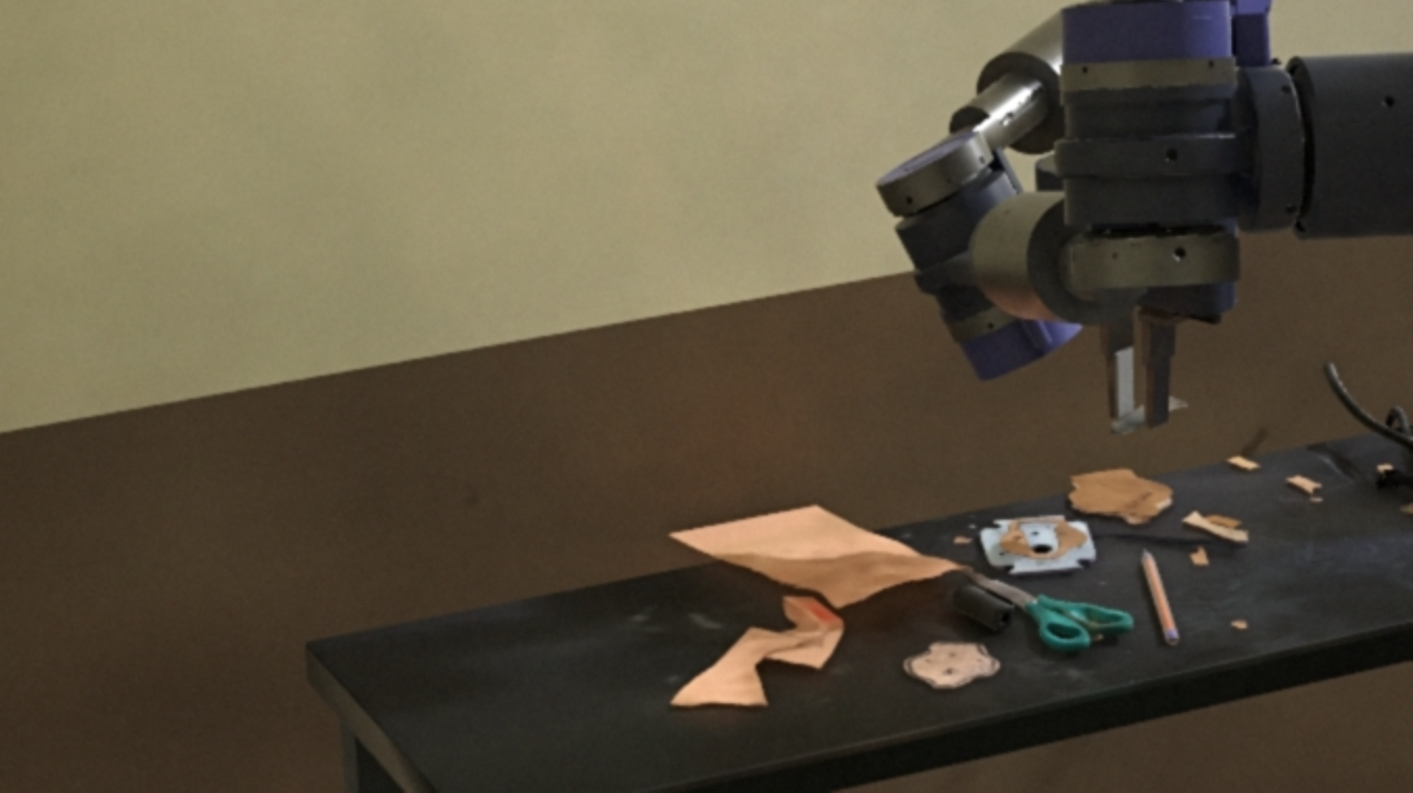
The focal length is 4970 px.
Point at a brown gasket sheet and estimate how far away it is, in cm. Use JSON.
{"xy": [1117, 495], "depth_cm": 362.9}
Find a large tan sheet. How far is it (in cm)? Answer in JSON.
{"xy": [812, 537], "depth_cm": 358.4}
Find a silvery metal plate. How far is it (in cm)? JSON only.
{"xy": [1088, 551], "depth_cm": 352.8}
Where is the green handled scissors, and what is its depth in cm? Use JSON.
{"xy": [1069, 618], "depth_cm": 341.1}
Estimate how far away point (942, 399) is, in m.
3.692
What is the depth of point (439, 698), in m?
3.353
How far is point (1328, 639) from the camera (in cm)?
338.2
